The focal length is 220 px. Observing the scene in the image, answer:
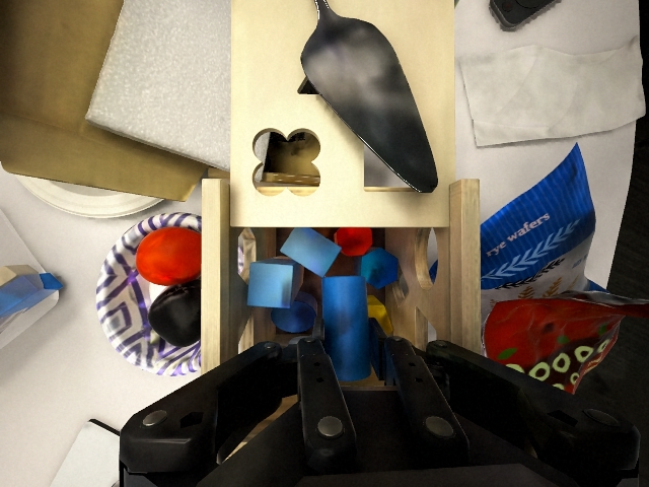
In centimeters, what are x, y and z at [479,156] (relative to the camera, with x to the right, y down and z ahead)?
(17.8, -10.0, 25.8)

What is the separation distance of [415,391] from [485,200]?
26.6 centimetres

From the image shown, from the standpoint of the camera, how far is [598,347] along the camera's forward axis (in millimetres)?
173

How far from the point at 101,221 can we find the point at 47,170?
0.485 ft

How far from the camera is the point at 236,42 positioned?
0.408 ft

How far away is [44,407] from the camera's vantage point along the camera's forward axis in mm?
248

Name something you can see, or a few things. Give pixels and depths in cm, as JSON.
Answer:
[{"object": "white cloth", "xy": [613, 90], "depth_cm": 26.0}, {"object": "metal cake server", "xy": [361, 96], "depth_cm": 11.5}]

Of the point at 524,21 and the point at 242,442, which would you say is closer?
the point at 242,442

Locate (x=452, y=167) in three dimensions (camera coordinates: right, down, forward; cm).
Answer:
(7.1, -4.2, 12.5)

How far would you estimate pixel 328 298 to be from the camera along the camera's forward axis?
142mm

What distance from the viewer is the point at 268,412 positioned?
0.309 ft

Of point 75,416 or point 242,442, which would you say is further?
point 75,416

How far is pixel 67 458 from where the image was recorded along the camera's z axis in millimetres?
243

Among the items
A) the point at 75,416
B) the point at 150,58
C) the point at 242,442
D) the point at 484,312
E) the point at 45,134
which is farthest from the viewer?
the point at 75,416

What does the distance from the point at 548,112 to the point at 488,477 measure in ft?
1.241

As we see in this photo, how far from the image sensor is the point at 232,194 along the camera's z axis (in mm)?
123

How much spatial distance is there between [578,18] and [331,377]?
0.465 m

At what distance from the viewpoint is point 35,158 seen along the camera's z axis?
13.1cm
